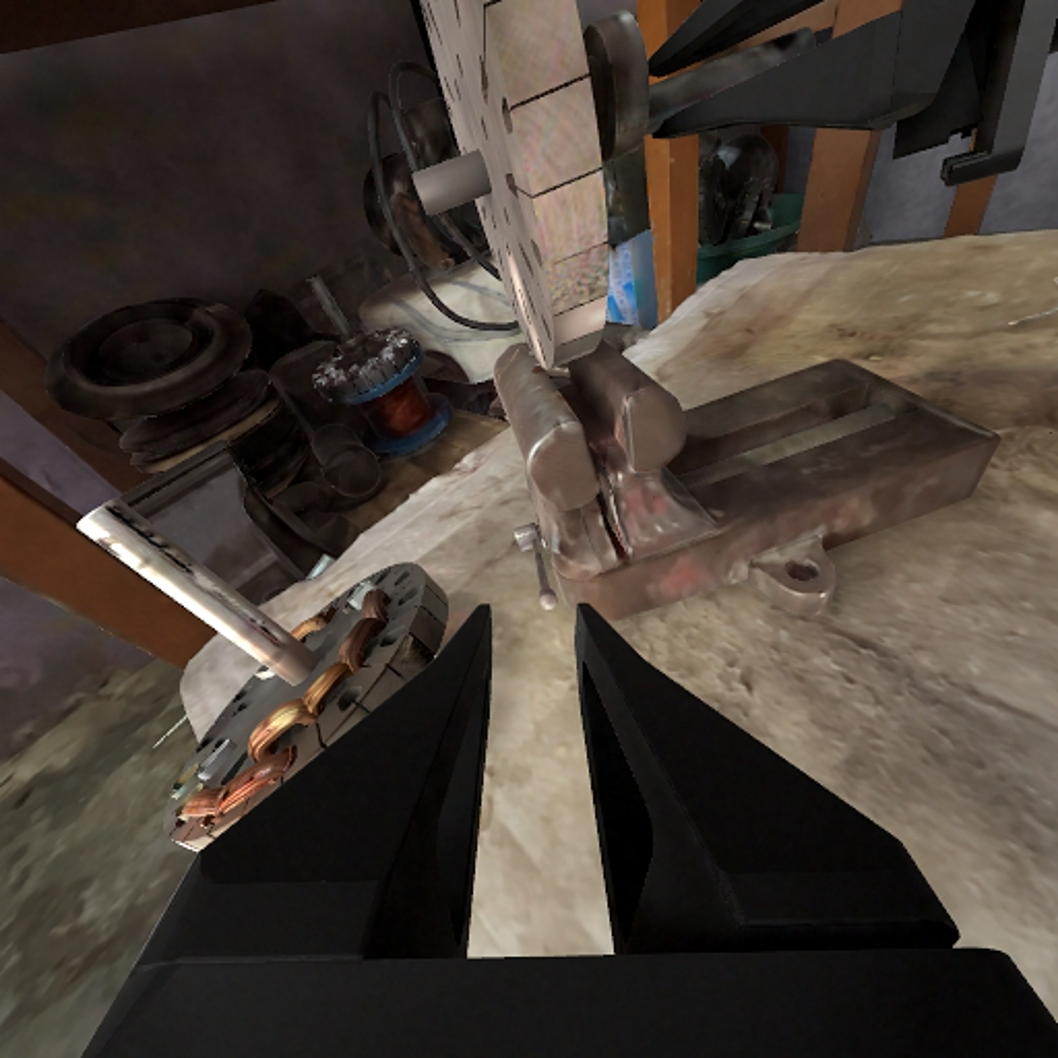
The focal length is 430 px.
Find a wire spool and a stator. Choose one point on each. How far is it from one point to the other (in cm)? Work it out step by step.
Wire spool: at (399, 408), depth ≈ 61.1 cm
Stator: at (546, 201), depth ≈ 10.9 cm
Difference across the image ≈ 20.7 cm
Depth difference = 61.1 - 10.9 = 50.2 cm
Total distance = √(difference across the image² + depth difference²) = √(20.7² + 50.2²) = 54.3 cm
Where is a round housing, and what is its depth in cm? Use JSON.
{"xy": [143, 375], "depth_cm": 53.8}
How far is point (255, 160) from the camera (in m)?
0.68
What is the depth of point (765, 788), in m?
0.05
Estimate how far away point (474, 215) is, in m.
0.57
